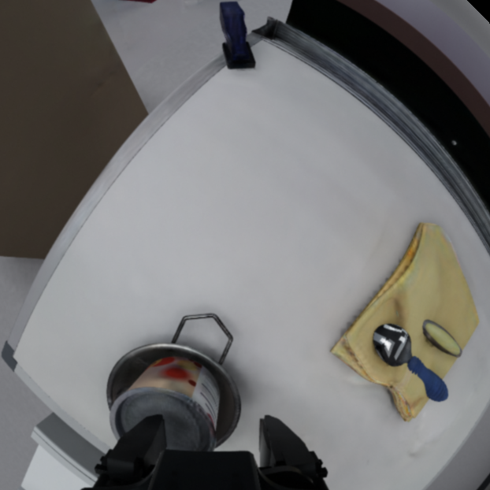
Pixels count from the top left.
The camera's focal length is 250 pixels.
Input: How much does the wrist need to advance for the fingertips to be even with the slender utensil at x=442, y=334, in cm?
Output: 4.2 centimeters
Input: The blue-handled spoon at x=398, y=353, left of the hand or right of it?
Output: right
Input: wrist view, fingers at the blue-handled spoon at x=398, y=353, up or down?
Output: up
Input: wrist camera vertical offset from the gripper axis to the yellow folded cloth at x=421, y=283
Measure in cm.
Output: 8.2 centimeters up
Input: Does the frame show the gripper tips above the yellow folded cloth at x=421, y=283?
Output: no
